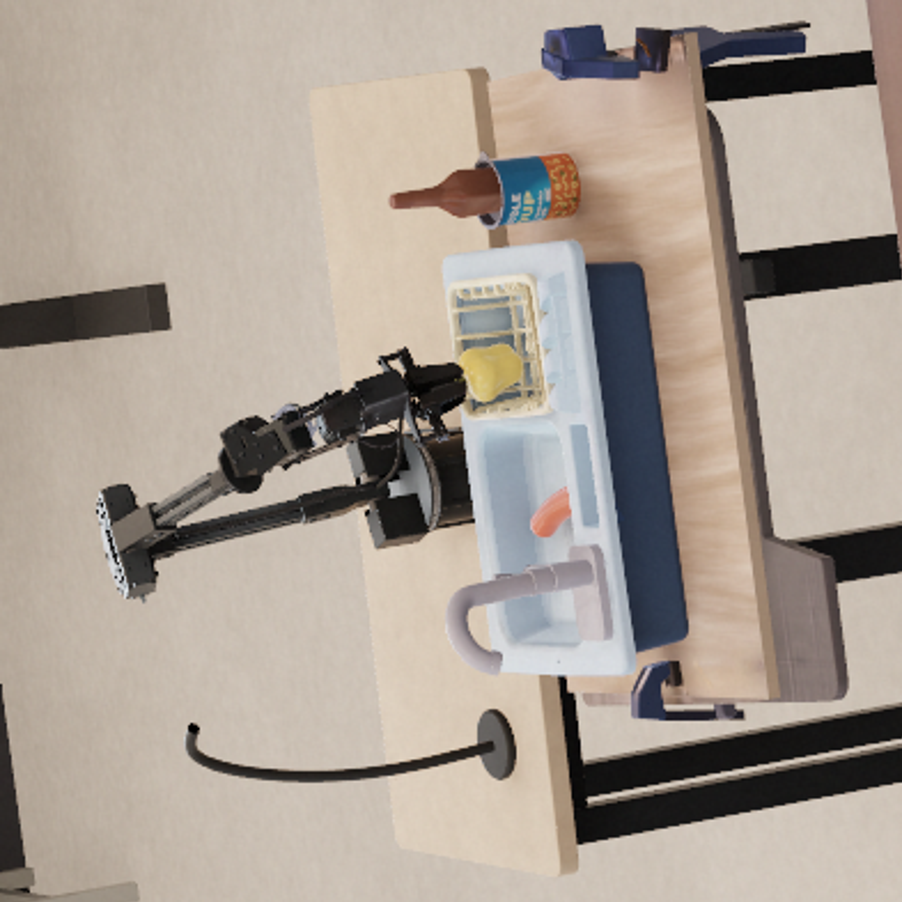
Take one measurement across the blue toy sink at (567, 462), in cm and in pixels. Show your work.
Real span ~ 39.7 cm
Opposite edges: (539, 243), (595, 676)
Apparent span = sqrt((595 - 539)**2 + (676 - 243)**2) = 437 px
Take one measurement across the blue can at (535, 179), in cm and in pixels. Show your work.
Real span ~ 6.1 cm
Opposite edges: (532, 153), (540, 219)
Apparent span = sqrt((540 - 532)**2 + (219 - 153)**2) = 66 px
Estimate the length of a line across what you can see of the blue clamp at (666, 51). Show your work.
Real span ~ 25.2 cm
Opposite edges: (541, 54), (805, 48)
Apparent span = sqrt((805 - 541)**2 + (54 - 48)**2) = 264 px
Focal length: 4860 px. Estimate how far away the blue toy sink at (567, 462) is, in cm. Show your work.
Distance = focal length * real span / apparent span = 4860 * 39.7 / 437 = 441.5 cm
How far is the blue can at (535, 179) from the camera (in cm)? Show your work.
Distance = focal length * real span / apparent span = 4860 * 6.1 / 66 = 449.2 cm
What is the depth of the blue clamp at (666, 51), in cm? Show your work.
Distance = focal length * real span / apparent span = 4860 * 25.2 / 264 = 463.9 cm
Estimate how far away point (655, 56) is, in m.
4.310
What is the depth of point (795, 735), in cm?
530.1
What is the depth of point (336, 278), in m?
5.043
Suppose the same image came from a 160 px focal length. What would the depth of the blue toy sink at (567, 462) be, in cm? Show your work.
Distance = focal length * real span / apparent span = 160 * 39.7 / 437 = 14.5 cm
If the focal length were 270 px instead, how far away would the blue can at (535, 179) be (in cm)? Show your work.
Distance = focal length * real span / apparent span = 270 * 6.1 / 66 = 25.0 cm
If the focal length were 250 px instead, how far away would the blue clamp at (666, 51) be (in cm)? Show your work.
Distance = focal length * real span / apparent span = 250 * 25.2 / 264 = 23.9 cm
